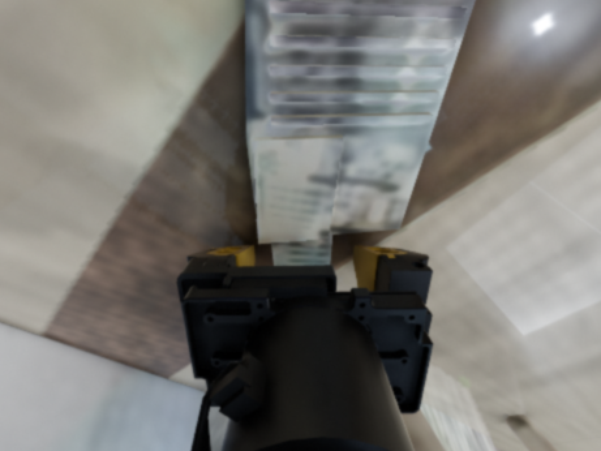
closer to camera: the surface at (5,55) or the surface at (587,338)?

The surface at (5,55) is nearer the lens.

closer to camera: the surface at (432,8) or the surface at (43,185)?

The surface at (432,8) is nearer the lens.

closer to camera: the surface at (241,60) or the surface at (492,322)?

The surface at (241,60) is nearer the lens.

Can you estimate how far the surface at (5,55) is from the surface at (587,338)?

approx 529 millimetres

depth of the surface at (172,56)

It's 118 millimetres away.

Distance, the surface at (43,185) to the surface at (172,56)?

About 128 millimetres.

